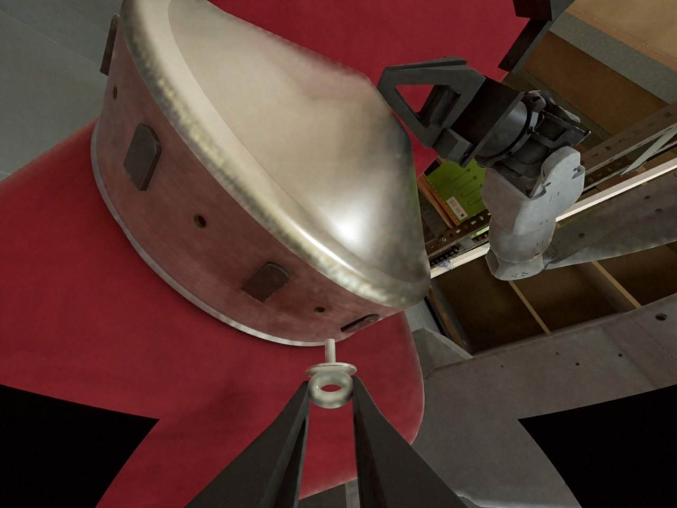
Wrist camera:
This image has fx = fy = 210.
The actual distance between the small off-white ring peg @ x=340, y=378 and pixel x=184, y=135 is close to 131 millimetres.
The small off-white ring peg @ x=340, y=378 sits 106 millimetres from the camera.
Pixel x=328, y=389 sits 182 millimetres from the camera.
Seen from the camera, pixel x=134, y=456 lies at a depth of 96 millimetres.
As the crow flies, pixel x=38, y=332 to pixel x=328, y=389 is 171 millimetres.
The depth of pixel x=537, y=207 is 297 millimetres.
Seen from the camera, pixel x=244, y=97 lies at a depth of 109 millimetres.
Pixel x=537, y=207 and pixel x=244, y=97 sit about 377 millimetres from each other.
